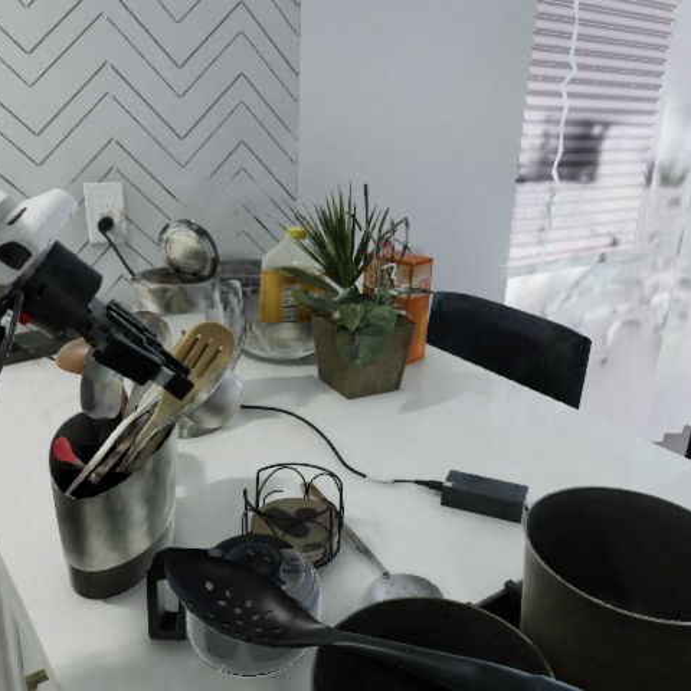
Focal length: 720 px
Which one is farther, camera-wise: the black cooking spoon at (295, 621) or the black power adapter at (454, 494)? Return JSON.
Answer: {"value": "black power adapter"}
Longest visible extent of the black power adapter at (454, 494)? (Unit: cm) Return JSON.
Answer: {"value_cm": 10.9}
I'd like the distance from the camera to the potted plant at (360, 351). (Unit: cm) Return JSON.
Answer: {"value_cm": 117.1}
